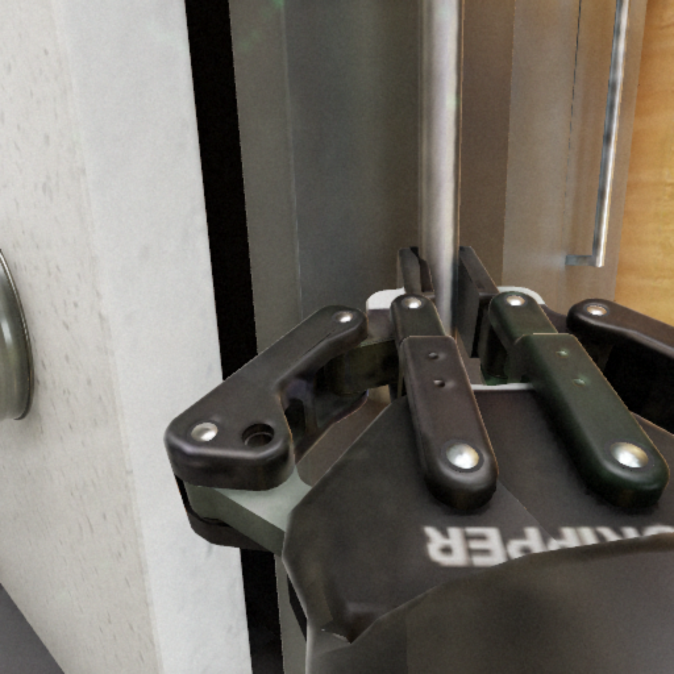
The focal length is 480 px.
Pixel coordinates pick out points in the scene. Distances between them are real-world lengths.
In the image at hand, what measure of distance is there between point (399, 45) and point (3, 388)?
0.191 metres

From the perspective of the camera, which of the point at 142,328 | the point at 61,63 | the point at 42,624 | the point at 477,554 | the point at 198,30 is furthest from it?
the point at 198,30

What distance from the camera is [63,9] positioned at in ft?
0.393

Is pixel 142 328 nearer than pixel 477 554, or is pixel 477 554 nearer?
pixel 477 554

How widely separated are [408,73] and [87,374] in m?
0.152

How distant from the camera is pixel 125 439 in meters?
0.147

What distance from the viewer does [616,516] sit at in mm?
74

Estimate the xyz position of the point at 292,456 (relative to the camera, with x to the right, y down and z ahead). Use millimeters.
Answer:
(-8, 22, 89)

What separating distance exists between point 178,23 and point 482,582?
16.3cm

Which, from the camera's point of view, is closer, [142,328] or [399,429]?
[399,429]

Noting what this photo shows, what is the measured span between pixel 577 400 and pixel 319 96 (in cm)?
11.1

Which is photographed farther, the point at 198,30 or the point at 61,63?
the point at 198,30

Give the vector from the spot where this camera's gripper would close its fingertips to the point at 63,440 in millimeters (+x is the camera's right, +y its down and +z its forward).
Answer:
(-136, 61, 12)

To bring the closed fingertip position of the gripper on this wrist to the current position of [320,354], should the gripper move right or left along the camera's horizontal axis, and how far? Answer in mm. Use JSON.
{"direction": "left", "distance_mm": 37}

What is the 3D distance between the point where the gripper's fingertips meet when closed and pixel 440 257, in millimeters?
19

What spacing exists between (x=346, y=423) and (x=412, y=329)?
0.070 metres

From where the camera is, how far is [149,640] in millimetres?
168

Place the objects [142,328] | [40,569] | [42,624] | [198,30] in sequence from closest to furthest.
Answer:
[142,328], [40,569], [42,624], [198,30]

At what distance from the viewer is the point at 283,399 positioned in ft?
0.333

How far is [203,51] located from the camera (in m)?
0.357

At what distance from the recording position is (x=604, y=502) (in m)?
0.076

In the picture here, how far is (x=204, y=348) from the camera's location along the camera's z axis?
16.5 centimetres

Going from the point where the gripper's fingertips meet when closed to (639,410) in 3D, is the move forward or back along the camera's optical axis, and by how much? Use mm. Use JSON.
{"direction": "back", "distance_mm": 48}

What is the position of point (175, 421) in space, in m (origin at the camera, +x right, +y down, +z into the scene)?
(-0.030, 0.016, 0.091)

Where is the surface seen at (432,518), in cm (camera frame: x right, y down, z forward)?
(1.5, 2.8, 7.4)

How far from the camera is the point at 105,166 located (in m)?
0.132

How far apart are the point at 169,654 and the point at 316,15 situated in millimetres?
213
